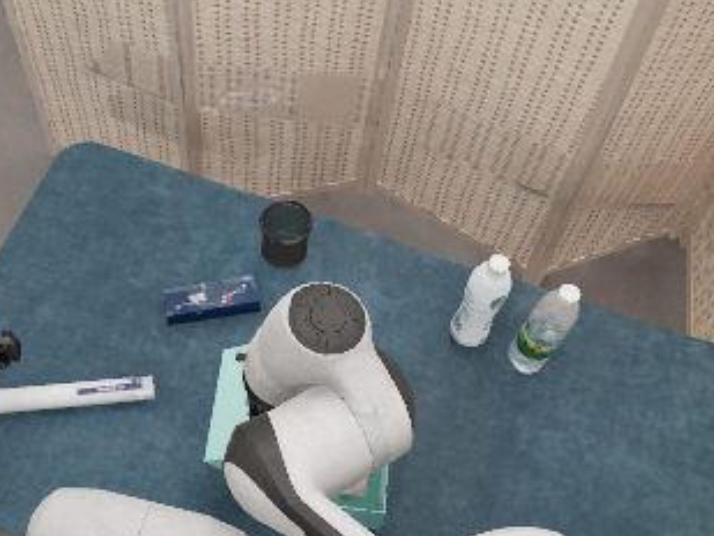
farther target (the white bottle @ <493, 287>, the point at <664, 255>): The point at <664, 255>
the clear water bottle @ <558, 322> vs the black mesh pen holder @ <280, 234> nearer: The clear water bottle
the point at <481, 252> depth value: 2.52 m
